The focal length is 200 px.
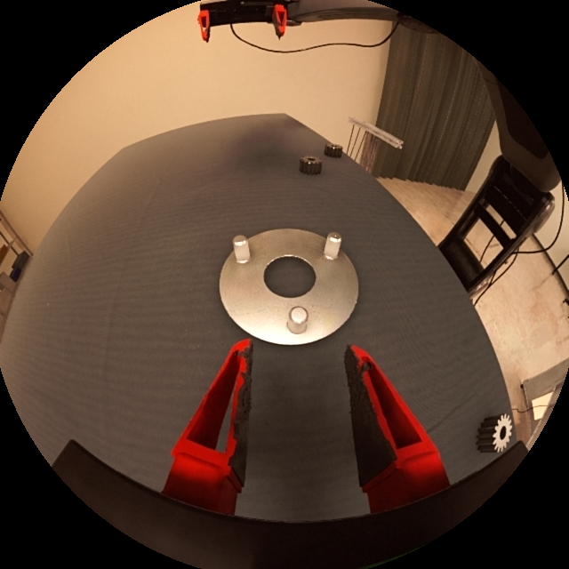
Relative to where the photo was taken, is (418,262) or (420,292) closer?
(420,292)

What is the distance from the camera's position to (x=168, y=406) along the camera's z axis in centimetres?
13.0

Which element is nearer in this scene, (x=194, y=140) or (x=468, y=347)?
(x=468, y=347)

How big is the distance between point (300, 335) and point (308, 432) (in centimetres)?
8.0

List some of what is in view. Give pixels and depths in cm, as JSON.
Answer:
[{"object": "metal gear", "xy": [313, 163], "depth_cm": 31.5}, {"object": "silver carrier plate", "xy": [324, 264], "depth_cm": 20.5}]

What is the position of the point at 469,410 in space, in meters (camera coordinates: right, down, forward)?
(0.190, 0.129, 0.118)

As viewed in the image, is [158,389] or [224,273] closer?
[158,389]

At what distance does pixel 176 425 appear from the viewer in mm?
122

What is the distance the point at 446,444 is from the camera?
0.341 feet

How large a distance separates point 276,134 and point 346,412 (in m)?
0.676

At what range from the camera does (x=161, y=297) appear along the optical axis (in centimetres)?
18.8

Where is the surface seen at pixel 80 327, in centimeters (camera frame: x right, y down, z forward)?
(-25.3, 5.3, 15.8)

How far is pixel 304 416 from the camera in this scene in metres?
0.133

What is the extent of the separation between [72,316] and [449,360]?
456 mm

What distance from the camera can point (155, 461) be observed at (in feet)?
0.324

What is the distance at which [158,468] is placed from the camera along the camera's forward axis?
0.315 ft

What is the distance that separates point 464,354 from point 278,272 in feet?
0.752

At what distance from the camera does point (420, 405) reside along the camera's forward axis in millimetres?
131
